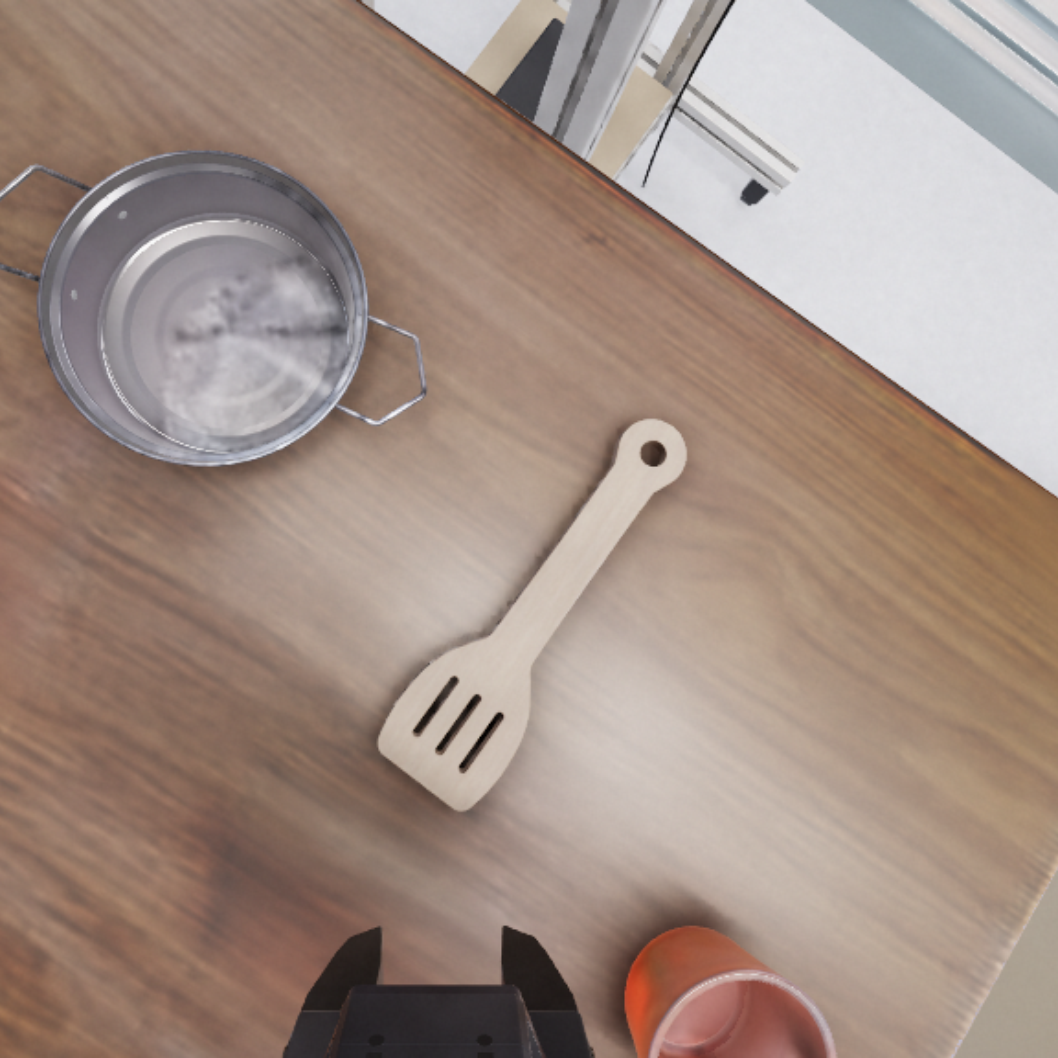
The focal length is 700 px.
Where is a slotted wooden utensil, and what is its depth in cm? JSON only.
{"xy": [535, 619], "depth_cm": 24.5}
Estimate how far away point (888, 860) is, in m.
0.262
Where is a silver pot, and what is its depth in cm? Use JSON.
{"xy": [168, 307], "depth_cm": 24.5}
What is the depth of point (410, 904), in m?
0.245
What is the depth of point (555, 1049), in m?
0.127
